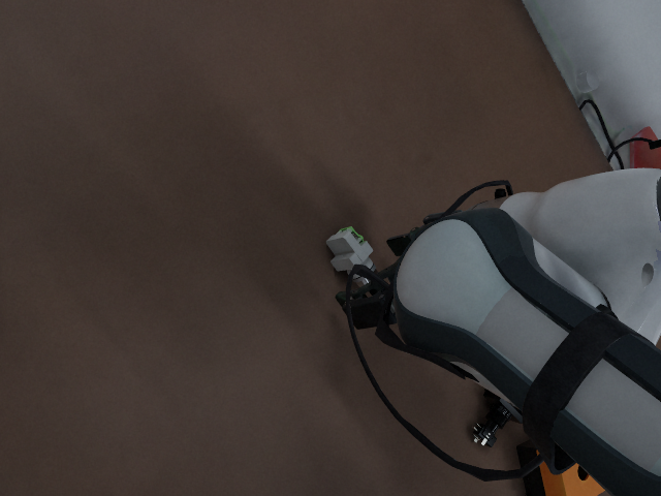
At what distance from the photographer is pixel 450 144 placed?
831mm

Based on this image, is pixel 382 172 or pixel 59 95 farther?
pixel 382 172

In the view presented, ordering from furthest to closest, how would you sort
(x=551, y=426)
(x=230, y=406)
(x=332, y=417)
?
(x=332, y=417) > (x=230, y=406) > (x=551, y=426)

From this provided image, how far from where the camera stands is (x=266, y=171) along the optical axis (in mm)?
687

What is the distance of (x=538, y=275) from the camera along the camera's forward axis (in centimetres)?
34.3

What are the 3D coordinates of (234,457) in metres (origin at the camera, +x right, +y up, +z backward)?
(-0.091, -0.198, -0.631)

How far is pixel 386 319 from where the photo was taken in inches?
17.40

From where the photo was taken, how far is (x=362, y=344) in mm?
724

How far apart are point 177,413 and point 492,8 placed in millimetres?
666

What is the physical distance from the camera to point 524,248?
0.366 metres

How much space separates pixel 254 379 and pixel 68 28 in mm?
367

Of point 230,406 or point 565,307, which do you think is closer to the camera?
point 565,307

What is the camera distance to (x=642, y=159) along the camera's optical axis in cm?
105.7

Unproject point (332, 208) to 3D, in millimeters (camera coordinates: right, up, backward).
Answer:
(2, 43, -724)

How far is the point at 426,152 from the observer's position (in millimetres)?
807

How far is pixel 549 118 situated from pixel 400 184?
300 mm

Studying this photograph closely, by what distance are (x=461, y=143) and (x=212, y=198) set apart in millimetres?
350
